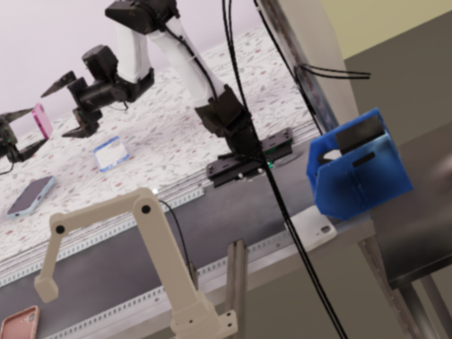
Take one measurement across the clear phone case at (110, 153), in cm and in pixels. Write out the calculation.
Physical span ≈ 7.7 cm
Endpoints: (96, 162), (124, 146)
Apparent span = √((124 − 96)² + (162 − 146)²) = 32 px
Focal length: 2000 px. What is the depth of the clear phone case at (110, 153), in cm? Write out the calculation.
Depth = focal length × physical span ÷ apparent span = 2000 × 7.7 ÷ 32 = 481.2 cm
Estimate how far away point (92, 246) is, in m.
4.258
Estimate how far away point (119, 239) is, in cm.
422.7
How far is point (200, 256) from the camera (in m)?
3.974
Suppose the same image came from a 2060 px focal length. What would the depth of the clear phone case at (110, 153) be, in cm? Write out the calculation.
Depth = focal length × physical span ÷ apparent span = 2060 × 7.7 ÷ 32 = 495.7 cm
